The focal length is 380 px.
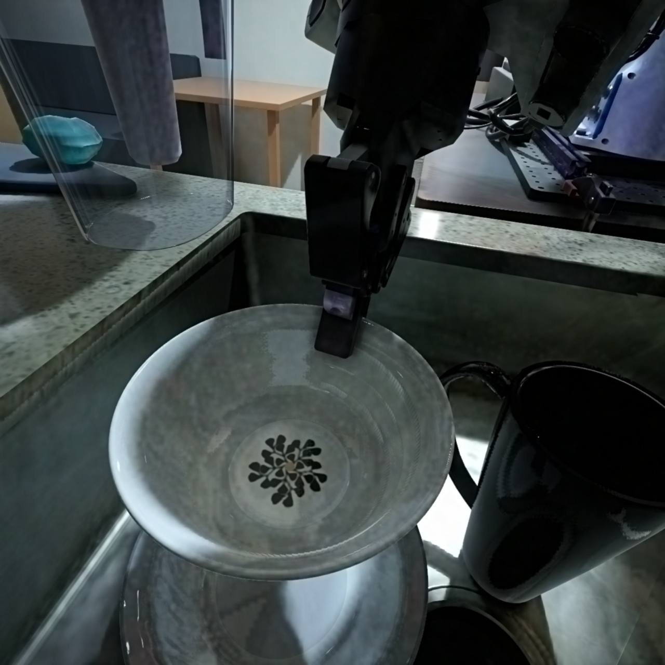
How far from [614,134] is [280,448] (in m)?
0.60

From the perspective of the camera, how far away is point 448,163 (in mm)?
598

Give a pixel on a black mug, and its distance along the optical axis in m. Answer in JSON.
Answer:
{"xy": [560, 504], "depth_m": 0.170}

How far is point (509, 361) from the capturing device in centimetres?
41.1

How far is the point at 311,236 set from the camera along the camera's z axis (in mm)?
176

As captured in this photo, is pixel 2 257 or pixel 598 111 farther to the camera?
pixel 598 111

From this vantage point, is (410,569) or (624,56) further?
(410,569)

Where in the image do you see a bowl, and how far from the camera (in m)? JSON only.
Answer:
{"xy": [251, 423], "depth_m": 0.227}

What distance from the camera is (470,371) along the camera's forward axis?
231 mm

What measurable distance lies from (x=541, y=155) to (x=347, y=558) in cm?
69.6

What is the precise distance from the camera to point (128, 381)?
27.4 centimetres

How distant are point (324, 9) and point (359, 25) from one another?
6.3 centimetres

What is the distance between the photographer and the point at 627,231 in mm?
435

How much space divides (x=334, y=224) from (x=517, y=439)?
132mm

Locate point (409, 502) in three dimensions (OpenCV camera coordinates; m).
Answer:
(0.028, 0.063, 0.142)

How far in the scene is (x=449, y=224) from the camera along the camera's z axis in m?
0.39

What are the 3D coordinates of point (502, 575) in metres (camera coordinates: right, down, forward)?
(0.104, 0.150, 0.235)

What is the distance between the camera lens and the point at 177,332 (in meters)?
0.32

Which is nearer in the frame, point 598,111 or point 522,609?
point 522,609
